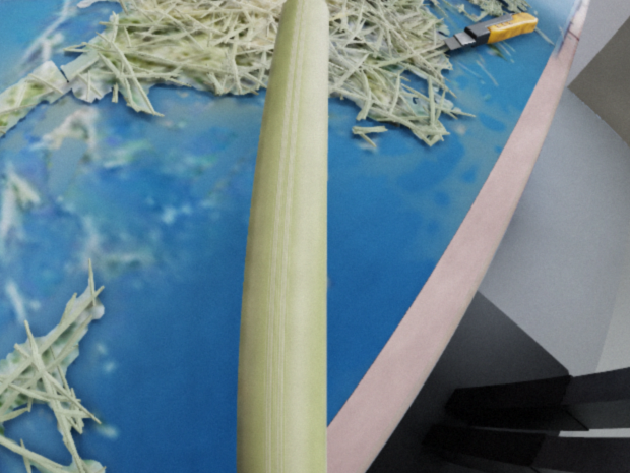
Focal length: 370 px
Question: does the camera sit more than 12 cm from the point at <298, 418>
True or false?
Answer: false

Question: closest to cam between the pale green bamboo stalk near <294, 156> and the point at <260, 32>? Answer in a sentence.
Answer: Checking the pale green bamboo stalk near <294, 156> against the point at <260, 32>, the one with less depth is the pale green bamboo stalk near <294, 156>.

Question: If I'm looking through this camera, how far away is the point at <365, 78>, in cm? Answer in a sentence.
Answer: The distance between the lens and the point at <365, 78> is 21.3 cm.

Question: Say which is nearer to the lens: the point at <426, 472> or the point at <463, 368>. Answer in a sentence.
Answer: Comparing the point at <426, 472> with the point at <463, 368>, the nearer to the camera is the point at <426, 472>.

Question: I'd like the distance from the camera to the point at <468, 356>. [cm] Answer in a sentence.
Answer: Seen from the camera, the point at <468, 356> lies at a depth of 75.6 cm.

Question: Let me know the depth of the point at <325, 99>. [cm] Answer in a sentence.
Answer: The point at <325, 99> has a depth from the camera of 11.7 cm.

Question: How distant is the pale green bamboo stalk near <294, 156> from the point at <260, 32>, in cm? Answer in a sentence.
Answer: The distance of the point at <260, 32> from the pale green bamboo stalk near <294, 156> is about 17.4 cm.

